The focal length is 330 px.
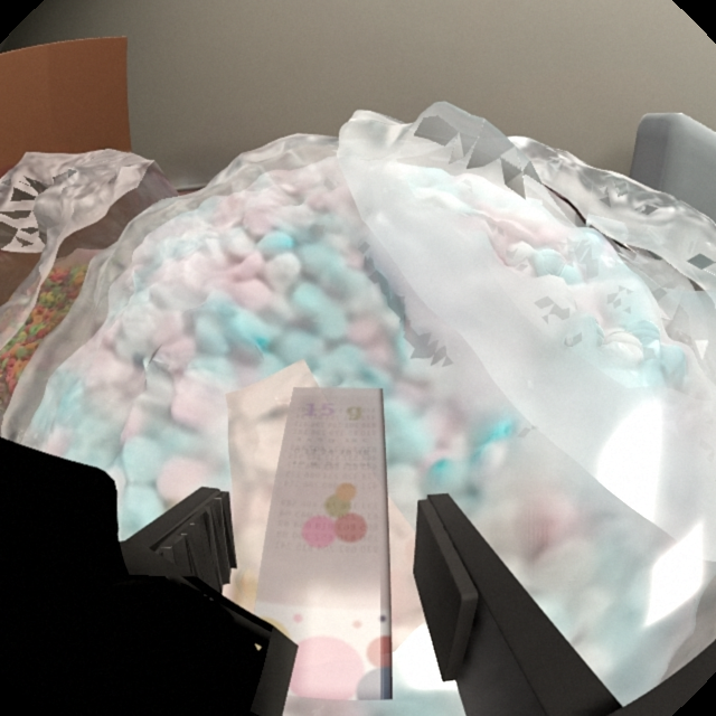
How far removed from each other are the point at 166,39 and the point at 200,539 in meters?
1.75

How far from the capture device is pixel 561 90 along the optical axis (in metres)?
0.58

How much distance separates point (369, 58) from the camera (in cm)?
71.0

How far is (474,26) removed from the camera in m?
0.55

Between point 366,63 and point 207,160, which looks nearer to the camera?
point 366,63

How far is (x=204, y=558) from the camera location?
6.6 centimetres

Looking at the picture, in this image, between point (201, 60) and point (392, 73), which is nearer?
point (392, 73)

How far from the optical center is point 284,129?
94.5 cm

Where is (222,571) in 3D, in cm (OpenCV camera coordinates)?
(-4.0, 6.2, 7.6)

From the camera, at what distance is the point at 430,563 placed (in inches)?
2.59

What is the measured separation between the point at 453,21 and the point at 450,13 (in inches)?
1.18

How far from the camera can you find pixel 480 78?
2.150 ft

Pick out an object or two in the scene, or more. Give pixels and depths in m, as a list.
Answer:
- dotted rectangular packet [308,519]: 0.110 m

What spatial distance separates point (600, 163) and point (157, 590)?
114.6cm

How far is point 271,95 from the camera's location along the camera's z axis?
87.0 cm

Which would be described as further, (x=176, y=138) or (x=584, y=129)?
(x=176, y=138)

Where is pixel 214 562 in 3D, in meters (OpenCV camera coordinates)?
(-0.039, 0.055, 0.071)

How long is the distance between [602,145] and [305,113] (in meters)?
0.95
